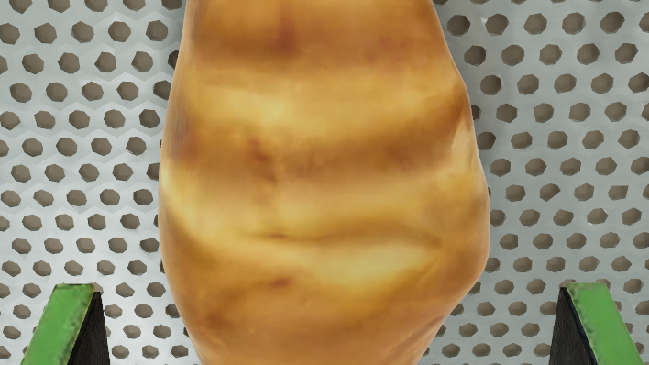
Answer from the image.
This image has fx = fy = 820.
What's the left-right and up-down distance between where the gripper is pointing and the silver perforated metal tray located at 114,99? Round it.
left by 5 centimetres, up by 2 centimetres

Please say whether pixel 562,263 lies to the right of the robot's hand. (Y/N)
Y

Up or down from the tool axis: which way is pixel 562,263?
down

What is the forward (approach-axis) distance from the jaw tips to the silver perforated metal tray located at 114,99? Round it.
4 centimetres

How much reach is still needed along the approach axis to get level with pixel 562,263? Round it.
4 centimetres

